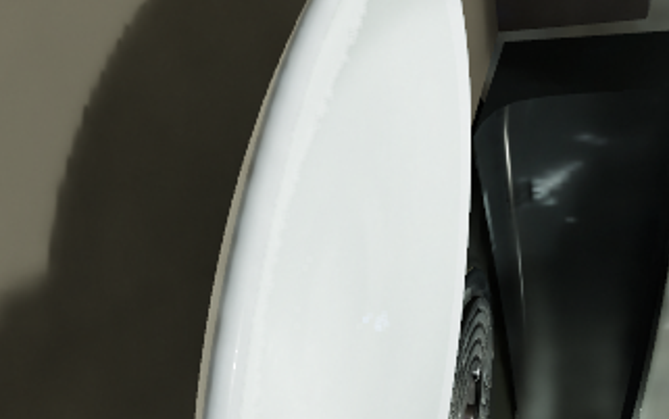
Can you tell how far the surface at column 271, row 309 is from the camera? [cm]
10.7
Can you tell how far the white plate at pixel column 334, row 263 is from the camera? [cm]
14.9
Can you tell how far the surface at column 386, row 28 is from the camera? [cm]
14.5
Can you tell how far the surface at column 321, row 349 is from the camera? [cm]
14.6
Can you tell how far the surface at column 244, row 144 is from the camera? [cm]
15.1
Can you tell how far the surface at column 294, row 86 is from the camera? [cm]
6.6
